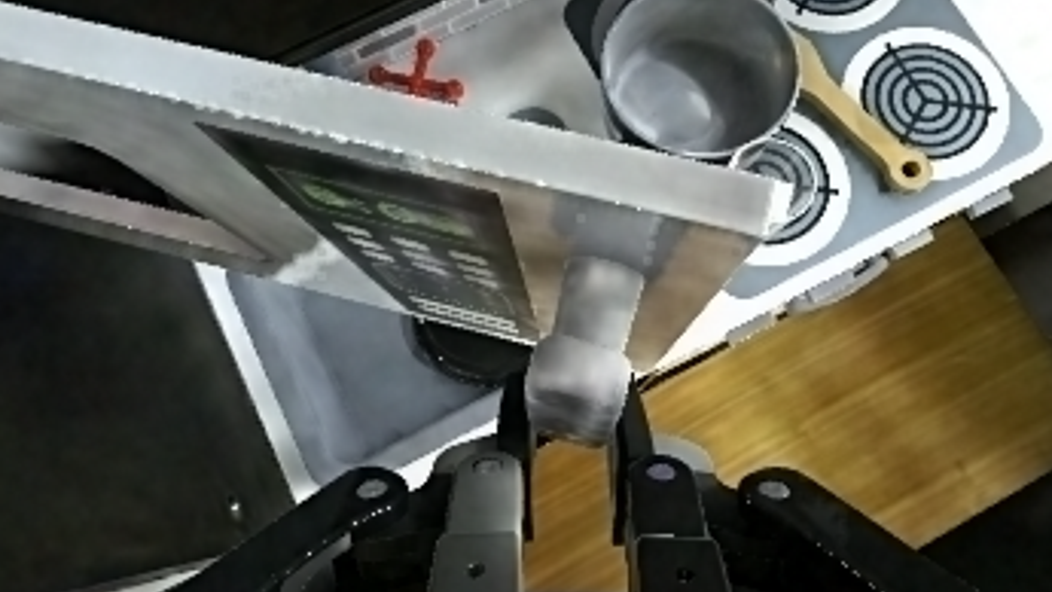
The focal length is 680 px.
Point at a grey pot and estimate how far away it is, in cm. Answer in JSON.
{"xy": [678, 86], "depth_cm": 48.3}
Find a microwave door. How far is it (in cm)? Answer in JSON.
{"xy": [172, 129], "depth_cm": 10.8}
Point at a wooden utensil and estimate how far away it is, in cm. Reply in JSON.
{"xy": [849, 111], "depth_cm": 47.0}
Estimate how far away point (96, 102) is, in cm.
10.5
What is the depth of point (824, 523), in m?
0.106
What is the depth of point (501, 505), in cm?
11.0
